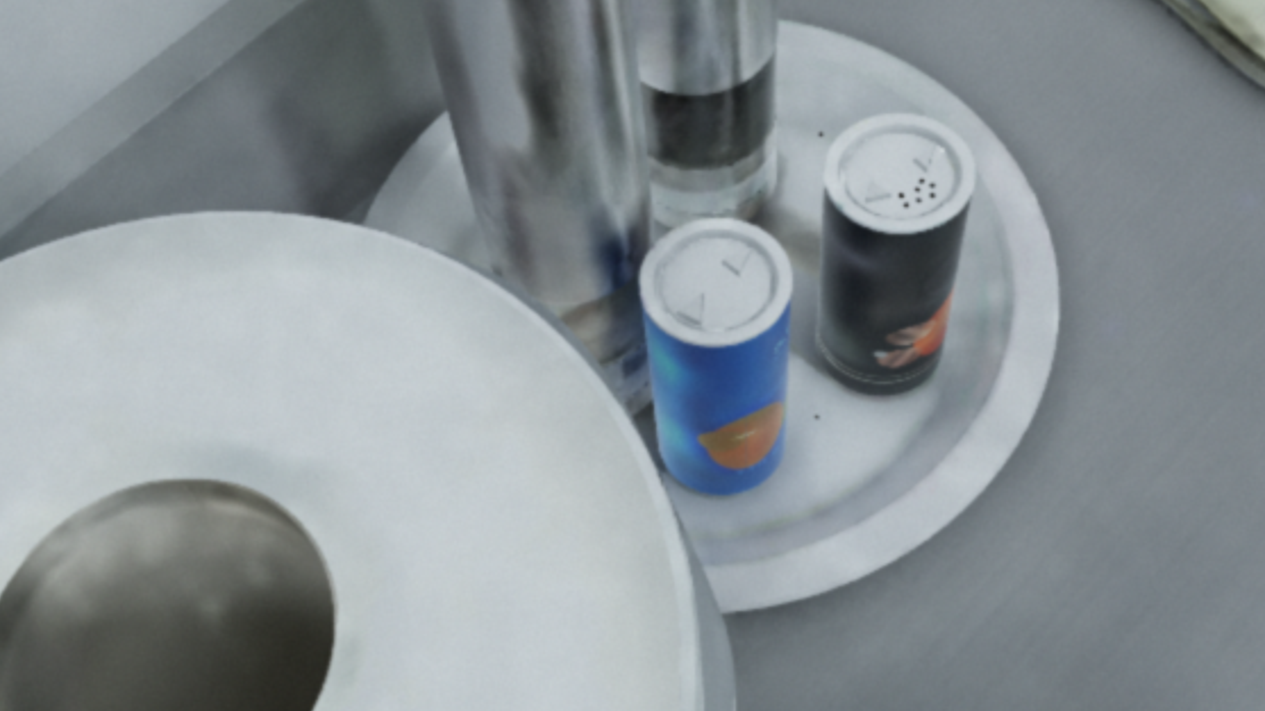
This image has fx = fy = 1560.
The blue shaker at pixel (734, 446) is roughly 3.8 cm across.
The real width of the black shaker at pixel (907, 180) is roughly 3.9 cm.
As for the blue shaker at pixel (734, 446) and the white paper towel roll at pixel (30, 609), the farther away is the blue shaker.
